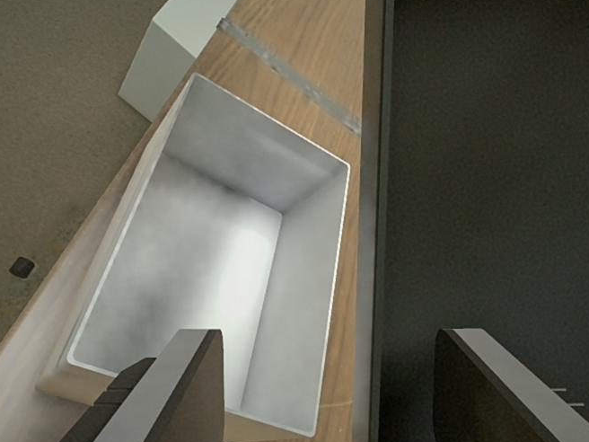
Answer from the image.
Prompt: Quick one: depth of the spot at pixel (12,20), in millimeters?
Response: Roughly 1256 millimeters.

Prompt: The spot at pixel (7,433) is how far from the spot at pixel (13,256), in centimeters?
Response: That's roughly 95.9 centimeters.

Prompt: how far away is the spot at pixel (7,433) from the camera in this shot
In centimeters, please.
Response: That's 21.6 centimeters.

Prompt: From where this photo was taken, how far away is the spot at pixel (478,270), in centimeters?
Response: 8.8 centimeters or so.

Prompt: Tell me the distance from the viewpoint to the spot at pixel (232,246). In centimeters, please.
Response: Somewhere near 31.7 centimeters.

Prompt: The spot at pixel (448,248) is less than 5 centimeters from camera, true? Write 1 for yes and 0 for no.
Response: 0

